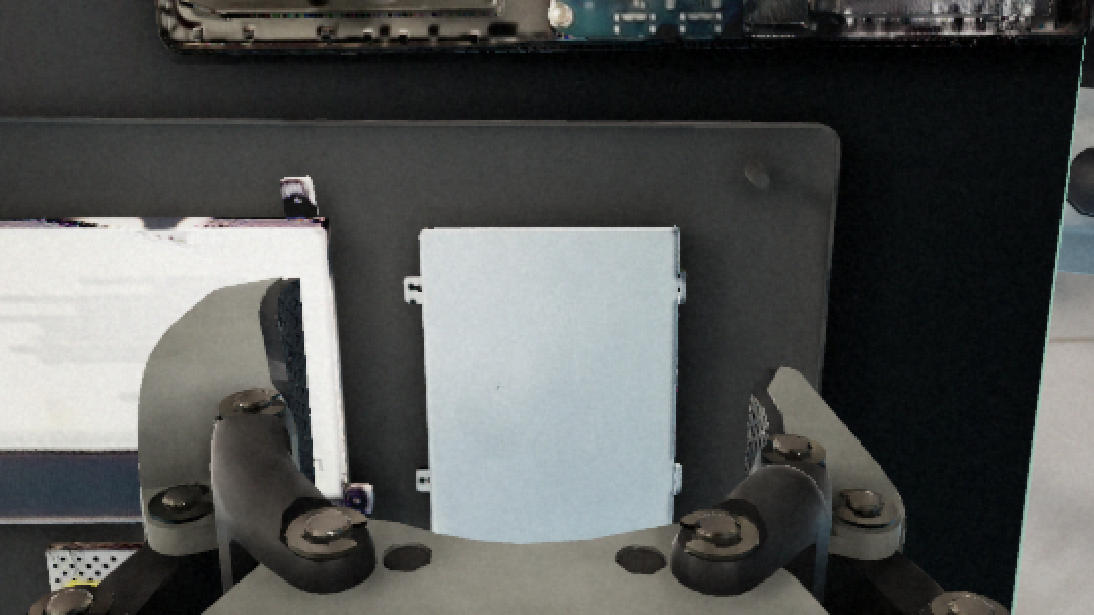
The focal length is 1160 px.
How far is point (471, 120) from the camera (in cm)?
31.6
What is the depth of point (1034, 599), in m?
1.260
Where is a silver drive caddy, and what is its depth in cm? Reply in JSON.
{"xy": [553, 325], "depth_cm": 33.3}
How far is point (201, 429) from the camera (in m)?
0.158
